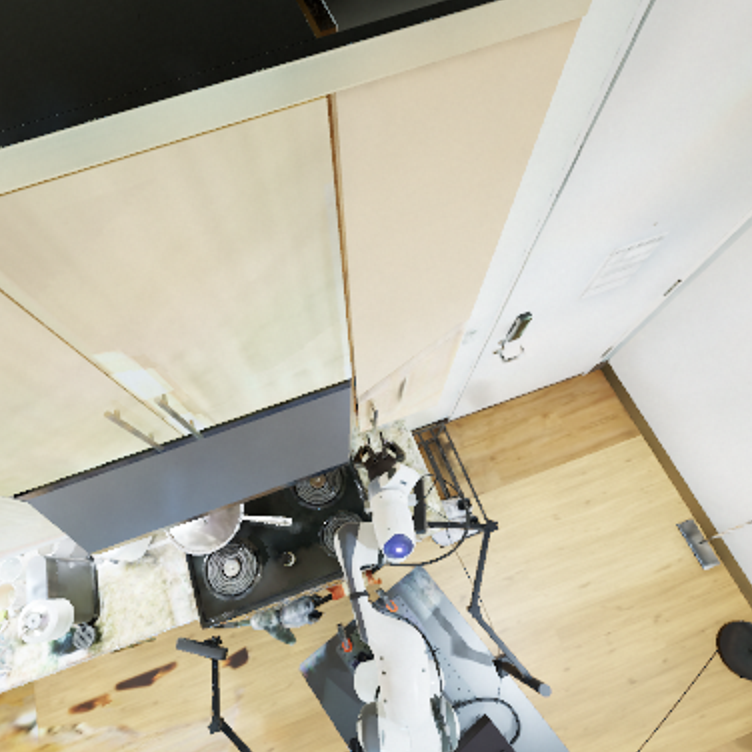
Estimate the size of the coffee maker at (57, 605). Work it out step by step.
Actual span ≈ 27.4 cm
Opposite edges: (56, 556), (59, 637)
Span in the image = sqrt((59 - 56)^2 + (637 - 556)^2) = 81 px
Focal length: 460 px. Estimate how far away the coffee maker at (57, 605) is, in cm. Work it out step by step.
Depth = focal length * actual span / span in the image = 460 * 27.4 / 81 = 155.6 cm
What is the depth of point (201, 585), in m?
1.76
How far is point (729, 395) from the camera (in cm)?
213.4
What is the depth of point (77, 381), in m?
0.68
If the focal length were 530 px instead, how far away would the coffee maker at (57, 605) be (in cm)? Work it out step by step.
Depth = focal length * actual span / span in the image = 530 * 27.4 / 81 = 179.3 cm
